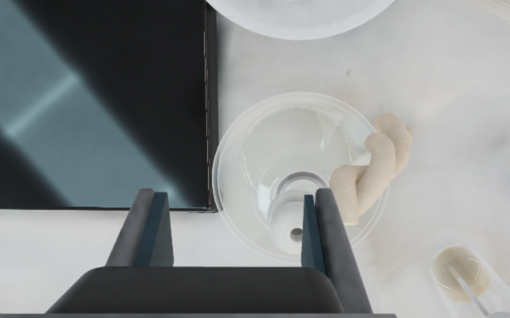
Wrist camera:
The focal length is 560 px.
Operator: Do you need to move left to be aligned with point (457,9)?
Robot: No.
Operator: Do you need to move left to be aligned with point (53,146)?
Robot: Yes.
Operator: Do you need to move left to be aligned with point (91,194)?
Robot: Yes.
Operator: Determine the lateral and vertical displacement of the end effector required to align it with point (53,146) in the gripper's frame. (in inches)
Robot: Left: 3.7 in / down: 1.9 in.
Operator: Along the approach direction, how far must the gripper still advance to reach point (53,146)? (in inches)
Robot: About 5.1 in.
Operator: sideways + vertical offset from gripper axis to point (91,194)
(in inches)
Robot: Left: 3.1 in / down: 2.8 in.
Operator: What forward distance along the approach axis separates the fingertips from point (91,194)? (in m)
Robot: About 0.123 m.
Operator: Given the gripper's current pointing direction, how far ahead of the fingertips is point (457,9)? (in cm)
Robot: About 15.2 cm.
